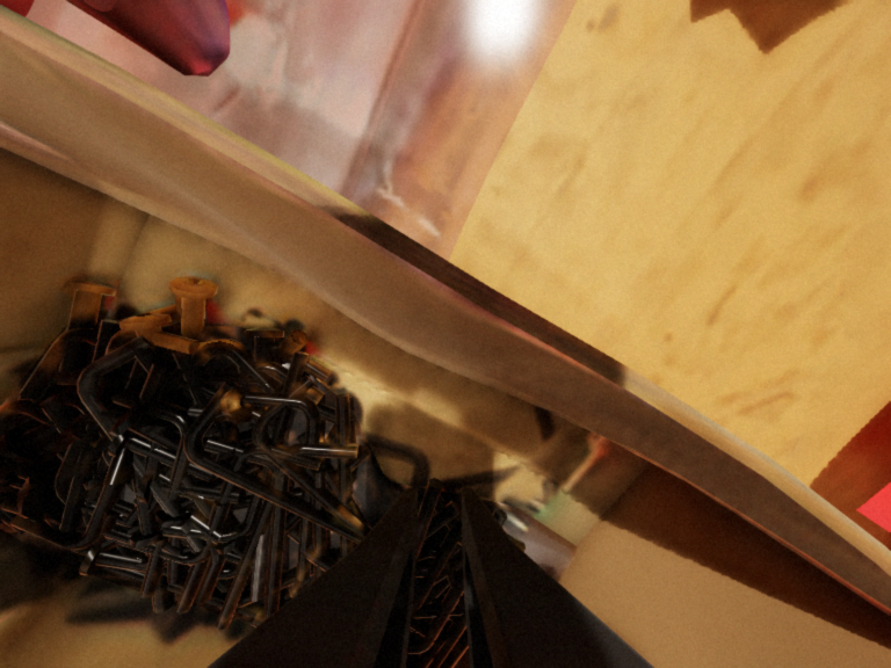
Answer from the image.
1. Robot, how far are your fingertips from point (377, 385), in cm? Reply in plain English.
Measured at the fingertips, my distance to point (377, 385) is 4.1 cm.
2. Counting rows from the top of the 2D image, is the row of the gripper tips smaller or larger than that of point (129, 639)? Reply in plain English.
The row number is smaller for the gripper tips.
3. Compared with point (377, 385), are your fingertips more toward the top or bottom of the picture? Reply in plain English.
The fingertips are nearer the bottom of the picture than point (377, 385).
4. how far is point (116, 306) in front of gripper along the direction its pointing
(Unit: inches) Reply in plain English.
Only counting the approach direction, point (116, 306) is forward of the fingertip plane by 0.9 in.
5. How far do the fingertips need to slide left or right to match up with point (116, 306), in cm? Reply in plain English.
Relative to the jaws, the side-to-side position of point (116, 306) is 10.7 cm left.
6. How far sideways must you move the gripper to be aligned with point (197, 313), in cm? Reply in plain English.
Centering the tool tip on point (197, 313) calls for a sideways translation of 7.2 cm left.
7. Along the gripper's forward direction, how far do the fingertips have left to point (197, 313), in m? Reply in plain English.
The fingertips would draw level with point (197, 313) after a forward move of 0.012 m.
